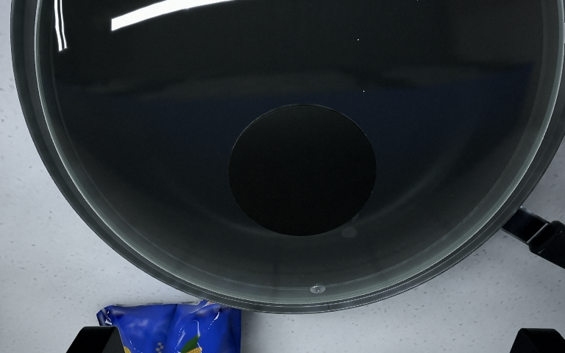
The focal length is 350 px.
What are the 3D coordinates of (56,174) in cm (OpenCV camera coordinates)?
(-12.5, -0.1, 19.2)

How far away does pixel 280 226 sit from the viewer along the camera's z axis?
0.146 meters

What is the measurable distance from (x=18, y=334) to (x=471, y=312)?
0.464m

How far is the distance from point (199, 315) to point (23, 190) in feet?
0.574

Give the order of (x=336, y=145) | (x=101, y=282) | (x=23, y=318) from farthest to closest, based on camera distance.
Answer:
1. (x=23, y=318)
2. (x=101, y=282)
3. (x=336, y=145)

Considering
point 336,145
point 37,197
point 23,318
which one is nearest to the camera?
point 336,145

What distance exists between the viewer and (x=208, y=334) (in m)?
0.293

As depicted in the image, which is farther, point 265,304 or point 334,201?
point 265,304

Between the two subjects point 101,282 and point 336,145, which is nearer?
point 336,145

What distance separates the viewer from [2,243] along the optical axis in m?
0.301

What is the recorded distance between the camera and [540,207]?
0.283m

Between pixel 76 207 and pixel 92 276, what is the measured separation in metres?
0.151

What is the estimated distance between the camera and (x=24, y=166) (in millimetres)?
265

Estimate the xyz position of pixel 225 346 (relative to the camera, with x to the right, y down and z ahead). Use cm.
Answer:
(-5.0, 14.8, 30.2)

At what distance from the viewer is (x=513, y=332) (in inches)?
14.12

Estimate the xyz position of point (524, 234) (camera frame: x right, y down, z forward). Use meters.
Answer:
(0.153, 0.037, 0.219)

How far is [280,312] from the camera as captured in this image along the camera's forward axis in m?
0.244

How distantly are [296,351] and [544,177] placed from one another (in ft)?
0.935

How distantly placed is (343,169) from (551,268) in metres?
0.300

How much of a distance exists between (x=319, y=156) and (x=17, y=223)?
29.0 centimetres

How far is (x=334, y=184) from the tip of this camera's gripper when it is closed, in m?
0.056

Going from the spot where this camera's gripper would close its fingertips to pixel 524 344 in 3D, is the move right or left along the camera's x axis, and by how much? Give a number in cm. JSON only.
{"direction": "right", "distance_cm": 4.3}

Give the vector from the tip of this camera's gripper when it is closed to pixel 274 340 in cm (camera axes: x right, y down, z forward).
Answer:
(-1.6, 13.7, 27.4)

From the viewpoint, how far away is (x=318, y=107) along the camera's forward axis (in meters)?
0.122

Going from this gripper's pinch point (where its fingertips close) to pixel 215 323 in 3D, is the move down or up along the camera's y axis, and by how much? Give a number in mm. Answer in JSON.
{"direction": "down", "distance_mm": 90}

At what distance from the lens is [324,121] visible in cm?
12.4

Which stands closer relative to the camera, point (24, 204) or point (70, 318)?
point (24, 204)
